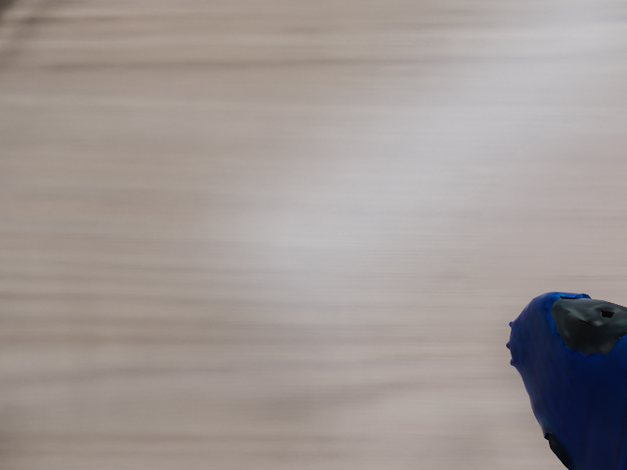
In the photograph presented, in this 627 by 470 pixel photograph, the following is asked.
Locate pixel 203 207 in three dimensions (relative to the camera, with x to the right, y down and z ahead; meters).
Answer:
(-0.026, -0.006, 0.176)

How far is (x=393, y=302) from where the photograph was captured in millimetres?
170

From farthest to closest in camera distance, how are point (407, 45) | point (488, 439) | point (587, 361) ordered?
point (407, 45)
point (488, 439)
point (587, 361)

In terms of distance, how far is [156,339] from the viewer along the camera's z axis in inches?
6.56

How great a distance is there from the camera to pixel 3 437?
0.160 m

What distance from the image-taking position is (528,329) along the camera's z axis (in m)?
0.115

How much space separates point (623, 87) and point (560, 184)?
3.1 centimetres

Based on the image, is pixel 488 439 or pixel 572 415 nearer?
pixel 572 415

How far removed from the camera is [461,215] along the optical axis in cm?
17.6

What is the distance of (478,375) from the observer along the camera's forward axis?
165 mm

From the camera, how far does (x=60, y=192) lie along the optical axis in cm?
17.6

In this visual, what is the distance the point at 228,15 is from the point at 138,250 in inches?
2.58

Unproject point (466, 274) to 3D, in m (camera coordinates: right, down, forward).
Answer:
(0.035, 0.009, 0.172)

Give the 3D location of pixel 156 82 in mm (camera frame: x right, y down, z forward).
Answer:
(-39, -38, 185)

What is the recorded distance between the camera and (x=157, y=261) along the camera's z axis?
0.172 meters

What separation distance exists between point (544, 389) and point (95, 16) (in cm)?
14.4

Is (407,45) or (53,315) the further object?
(407,45)

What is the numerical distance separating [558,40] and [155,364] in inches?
5.00

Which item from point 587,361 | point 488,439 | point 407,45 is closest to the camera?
point 587,361

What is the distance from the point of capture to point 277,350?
6.55 inches

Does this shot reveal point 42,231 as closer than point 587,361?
No

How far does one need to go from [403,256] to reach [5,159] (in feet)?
0.323
